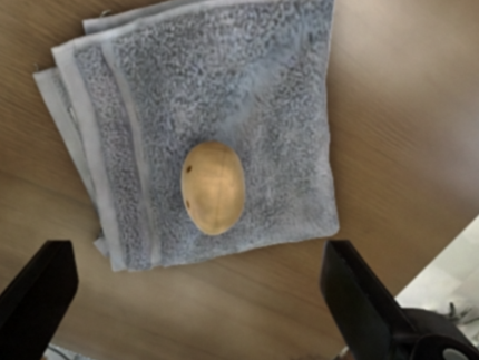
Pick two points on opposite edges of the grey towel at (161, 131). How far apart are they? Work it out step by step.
Actual span ≈ 17.9 cm
Endpoints: (68, 150), (326, 98)
Apparent span = √((326 − 68)² + (150 − 98)²) = 263 px
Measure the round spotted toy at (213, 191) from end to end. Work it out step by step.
Actual span ≈ 5.2 cm
Endpoints: (213, 140), (213, 234)
Apparent span = 234 − 140 = 94 px
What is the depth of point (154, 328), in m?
0.274
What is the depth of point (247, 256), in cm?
24.5
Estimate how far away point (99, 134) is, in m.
0.190
